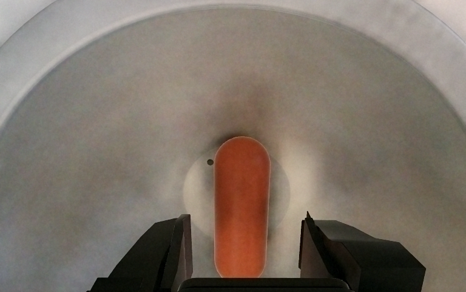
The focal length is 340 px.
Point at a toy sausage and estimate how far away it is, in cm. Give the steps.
Location: (239, 191)
Edge pixels: (214, 207), (268, 207)
Apparent span = 268 - 214 = 54 px
Real span: about 2.1 cm
Distance from the camera = focal length * real span / apparent span = 340 * 2.1 / 54 = 13.2 cm
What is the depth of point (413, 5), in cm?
7.3
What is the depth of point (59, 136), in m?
0.104
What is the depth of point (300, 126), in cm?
13.3
